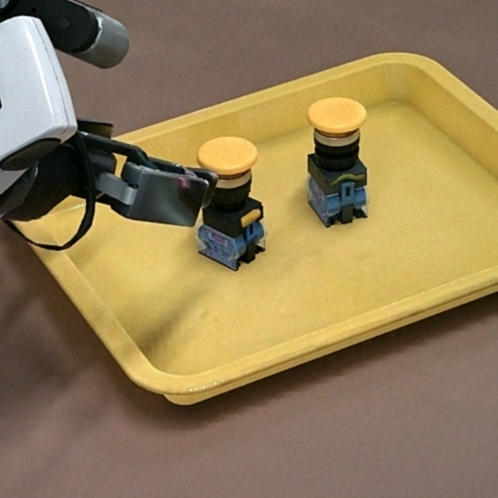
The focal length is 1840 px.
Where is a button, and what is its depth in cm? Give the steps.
Location: (240, 233)
Endpoints: (219, 137), (235, 271)
Apparent size = √((235 - 219)² + (271 - 137)²) = 135 px
True size ≈ 8.7 cm
Depth = focal length · true size / apparent size = 1840 · 8.7 / 135 = 118.6 cm
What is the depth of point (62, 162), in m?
0.98
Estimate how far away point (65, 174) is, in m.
0.98
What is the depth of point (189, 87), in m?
1.37
